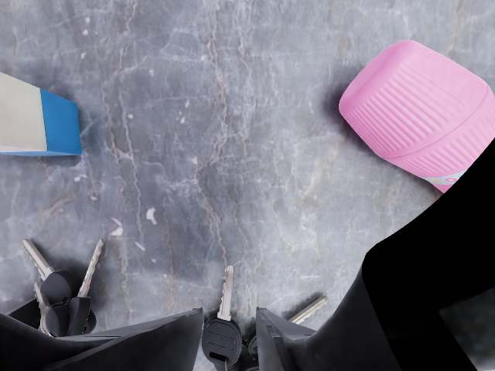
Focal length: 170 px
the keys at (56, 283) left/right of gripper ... left
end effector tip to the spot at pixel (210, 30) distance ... 6.3 inches
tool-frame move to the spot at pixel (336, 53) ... 2.6 inches right, 5.5 inches up, 1.7 inches forward
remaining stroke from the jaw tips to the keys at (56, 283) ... 0.4 inches
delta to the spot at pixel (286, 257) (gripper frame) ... 1.4 inches right, 0.3 inches up, 1.1 inches forward
